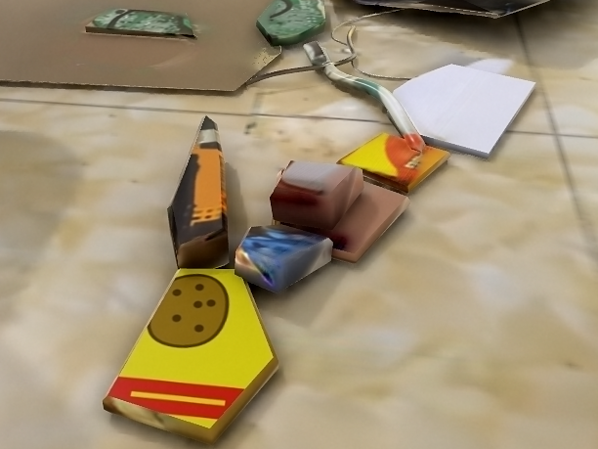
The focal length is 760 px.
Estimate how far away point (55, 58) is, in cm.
66.5
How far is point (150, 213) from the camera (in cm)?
49.9
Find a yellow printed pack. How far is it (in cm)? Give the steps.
Position in the image: (195, 324)
Edge pixels: (145, 325), (258, 391)
Span in the image = √((258 − 145)² + (391 − 325)²) = 131 px
Actual span ≈ 7.1 cm
Depth = focal length × actual span / span in the image = 760 × 7.1 / 131 = 41.2 cm
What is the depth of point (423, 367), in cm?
39.5
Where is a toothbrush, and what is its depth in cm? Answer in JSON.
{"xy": [359, 84], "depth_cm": 60.6}
